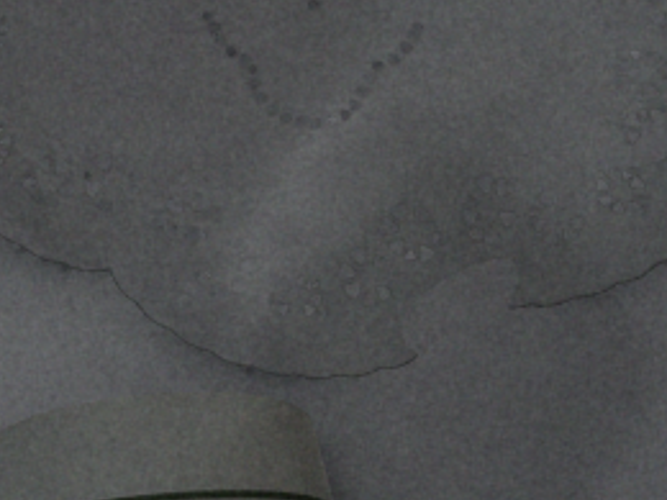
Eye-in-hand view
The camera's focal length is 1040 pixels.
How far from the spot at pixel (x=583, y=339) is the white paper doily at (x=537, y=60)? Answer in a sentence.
A string stretched from the white paper doily at (x=537, y=60) to the spot at pixel (x=583, y=339) would measure 0.070 metres.

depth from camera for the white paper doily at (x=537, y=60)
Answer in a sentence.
The photo places the white paper doily at (x=537, y=60) at a depth of 0.267 metres.

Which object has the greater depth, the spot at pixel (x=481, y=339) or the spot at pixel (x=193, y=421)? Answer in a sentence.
Of the two, the spot at pixel (x=481, y=339) and the spot at pixel (x=193, y=421), the farther is the spot at pixel (x=481, y=339).

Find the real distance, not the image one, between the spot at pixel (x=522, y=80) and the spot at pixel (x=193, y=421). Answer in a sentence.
Taking depth into account, the spot at pixel (x=522, y=80) and the spot at pixel (x=193, y=421) are 0.138 metres apart.

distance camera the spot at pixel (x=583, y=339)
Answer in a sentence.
Along the camera's viewing axis, the spot at pixel (x=583, y=339) is 0.247 metres out.

